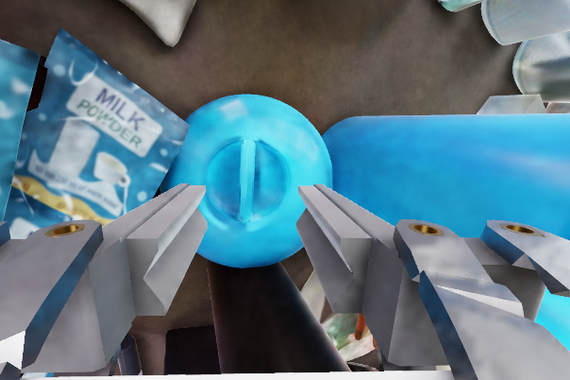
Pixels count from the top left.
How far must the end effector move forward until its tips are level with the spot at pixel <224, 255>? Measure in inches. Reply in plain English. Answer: The spot at pixel <224, 255> is 1.9 inches ahead.
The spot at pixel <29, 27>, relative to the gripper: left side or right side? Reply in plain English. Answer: Easy: left.
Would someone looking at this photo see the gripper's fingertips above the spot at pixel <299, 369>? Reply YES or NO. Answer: YES.
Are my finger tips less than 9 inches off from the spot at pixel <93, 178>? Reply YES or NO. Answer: YES
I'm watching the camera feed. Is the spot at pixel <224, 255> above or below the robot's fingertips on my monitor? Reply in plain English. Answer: The spot at pixel <224, 255> appears below the robot's fingertips in the image.
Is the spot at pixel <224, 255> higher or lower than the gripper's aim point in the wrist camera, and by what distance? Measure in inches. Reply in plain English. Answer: That's 2.2 inches down, gripper frame.
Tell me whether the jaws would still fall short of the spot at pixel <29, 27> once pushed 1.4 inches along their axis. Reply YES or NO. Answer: YES
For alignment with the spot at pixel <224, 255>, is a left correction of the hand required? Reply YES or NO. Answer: YES
